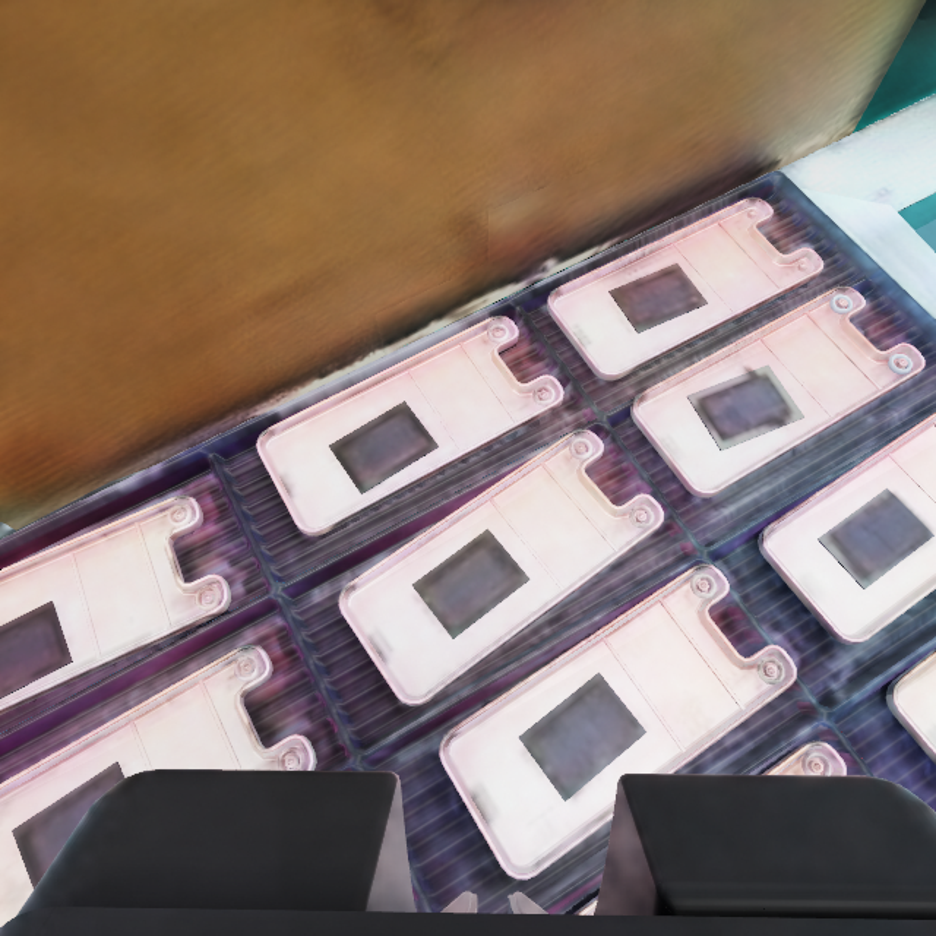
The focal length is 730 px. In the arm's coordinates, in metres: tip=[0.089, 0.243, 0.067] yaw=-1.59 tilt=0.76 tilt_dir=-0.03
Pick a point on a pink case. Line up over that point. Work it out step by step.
Pink case: at (879, 524)
Where the gripper would land: (486, 881)
Gap right in the image ≈ 0.128 m
Gap up in the image ≈ 0.102 m
Image right, in the arm's axes = (cos(yaw), sin(yaw)) = (cos(-1.59), sin(-1.59)) = (-0.019, -1.000)
Image up, in the arm's axes = (-sin(yaw), cos(yaw)) = (1.000, -0.019)
Move = gap right × image right + gap up × image up = 0.128 × (-0.019, -1.000) + 0.102 × (1.000, -0.019) = (0.100, -0.130) m
Target = tip + move = (0.089, 0.243) + (0.100, -0.130) = (0.189, 0.113) m
Distance to move = √(0.100² + (-0.130)²) = 0.164 m
Lined up to begin with (within 0.02 m)? 0.164 ≥ 0.02, so no
